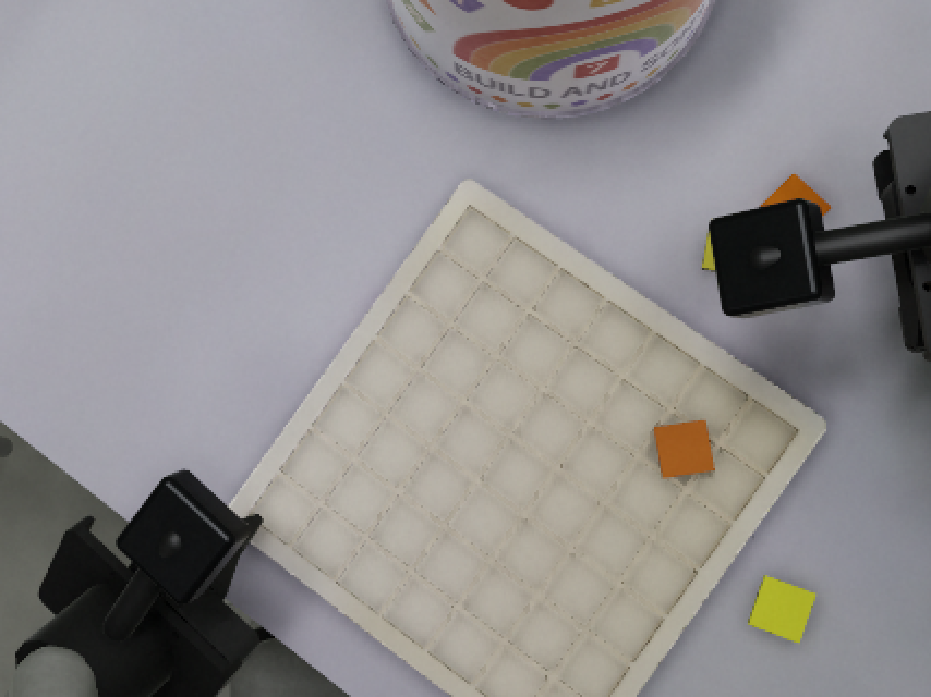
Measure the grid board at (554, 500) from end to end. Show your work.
Physical size ≈ 22.3 cm
Opposite edges: (341, 348), (700, 605)
Size in pixels = √((700 - 341)² + (605 - 348)²) = 442 px
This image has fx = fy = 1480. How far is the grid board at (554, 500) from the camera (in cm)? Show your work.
Distance from the camera = focal length × physical size / size in pixels = 1480 × 22.3 / 442 = 74.7 cm
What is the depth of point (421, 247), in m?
0.776
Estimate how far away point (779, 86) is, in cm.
76.5
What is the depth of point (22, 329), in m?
0.811
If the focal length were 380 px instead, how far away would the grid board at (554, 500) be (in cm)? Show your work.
Distance from the camera = focal length × physical size / size in pixels = 380 × 22.3 / 442 = 19.2 cm
